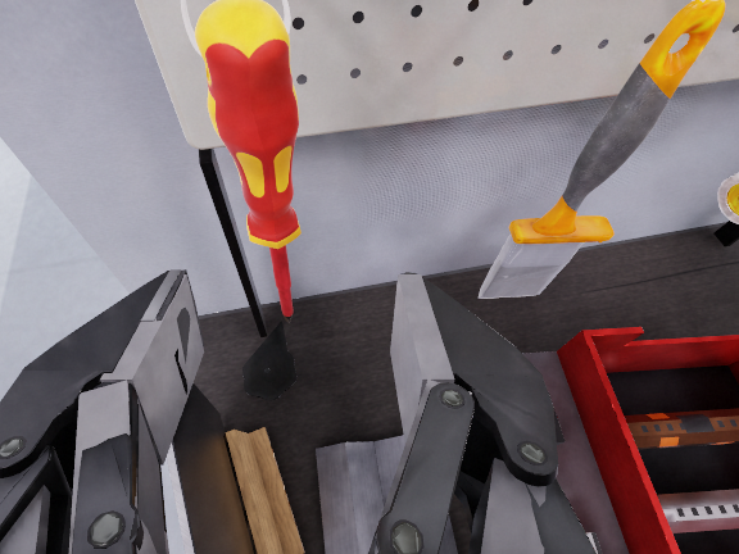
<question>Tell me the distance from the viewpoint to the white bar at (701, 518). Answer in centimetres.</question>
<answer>31.6 centimetres</answer>
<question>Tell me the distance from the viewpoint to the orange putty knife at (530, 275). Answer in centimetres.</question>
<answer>31.9 centimetres</answer>
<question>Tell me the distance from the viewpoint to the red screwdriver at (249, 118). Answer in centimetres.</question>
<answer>13.0 centimetres</answer>
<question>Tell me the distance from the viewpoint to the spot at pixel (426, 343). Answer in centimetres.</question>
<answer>9.0 centimetres</answer>
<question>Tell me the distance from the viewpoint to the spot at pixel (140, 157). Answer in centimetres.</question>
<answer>28.0 centimetres</answer>
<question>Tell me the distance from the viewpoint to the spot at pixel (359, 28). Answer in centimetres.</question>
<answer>20.9 centimetres</answer>
